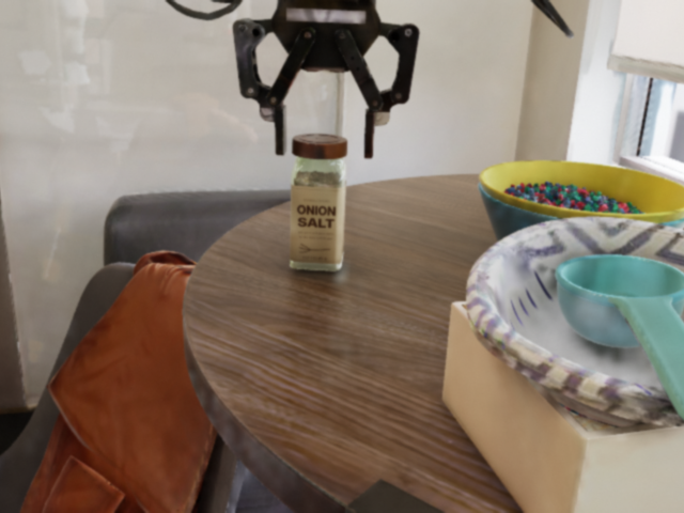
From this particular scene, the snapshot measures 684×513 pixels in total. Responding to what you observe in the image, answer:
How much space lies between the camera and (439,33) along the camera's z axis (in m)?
2.09

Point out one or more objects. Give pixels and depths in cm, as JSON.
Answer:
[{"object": "bottle", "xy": [323, 180], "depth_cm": 57.6}, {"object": "teal measuring scoop", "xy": [604, 312], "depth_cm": 33.2}]

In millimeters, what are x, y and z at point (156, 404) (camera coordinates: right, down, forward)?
(-263, 210, 1036)

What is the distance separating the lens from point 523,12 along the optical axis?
2117mm

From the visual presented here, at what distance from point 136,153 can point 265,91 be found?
1.56m

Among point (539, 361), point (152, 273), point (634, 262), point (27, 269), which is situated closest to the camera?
point (539, 361)

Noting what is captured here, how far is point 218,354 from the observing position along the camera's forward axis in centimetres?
46.4

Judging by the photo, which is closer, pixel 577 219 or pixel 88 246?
pixel 577 219

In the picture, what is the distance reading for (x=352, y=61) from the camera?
0.55 meters

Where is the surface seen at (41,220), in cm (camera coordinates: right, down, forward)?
(-84.0, -10.0, 204.3)

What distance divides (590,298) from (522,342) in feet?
0.17

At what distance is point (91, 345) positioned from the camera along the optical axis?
1.15 metres

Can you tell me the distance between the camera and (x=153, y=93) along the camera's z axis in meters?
1.99

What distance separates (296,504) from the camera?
0.36 meters

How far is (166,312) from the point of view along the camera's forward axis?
42.81 inches

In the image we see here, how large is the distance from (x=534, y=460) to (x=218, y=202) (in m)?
1.61

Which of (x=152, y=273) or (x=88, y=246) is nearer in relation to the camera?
(x=152, y=273)

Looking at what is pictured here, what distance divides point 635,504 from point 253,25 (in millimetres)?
417
